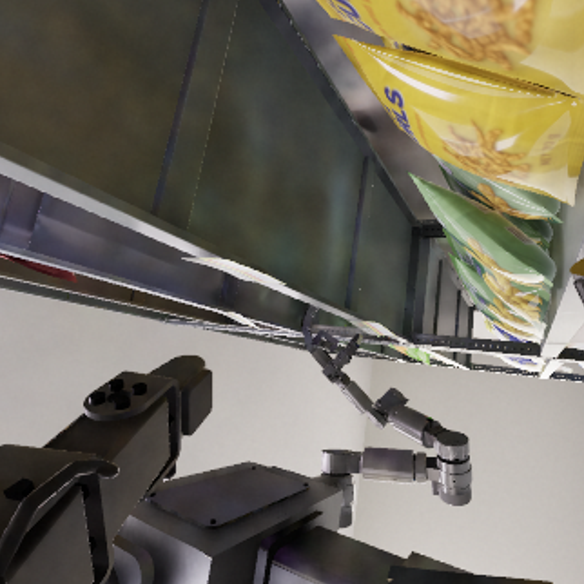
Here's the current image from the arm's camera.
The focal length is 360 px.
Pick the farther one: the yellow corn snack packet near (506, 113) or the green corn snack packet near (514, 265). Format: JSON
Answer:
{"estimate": "green corn snack packet"}
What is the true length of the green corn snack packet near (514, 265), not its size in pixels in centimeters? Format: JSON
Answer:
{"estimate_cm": 21}
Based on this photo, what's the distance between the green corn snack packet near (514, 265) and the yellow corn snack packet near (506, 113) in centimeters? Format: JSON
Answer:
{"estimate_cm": 21}
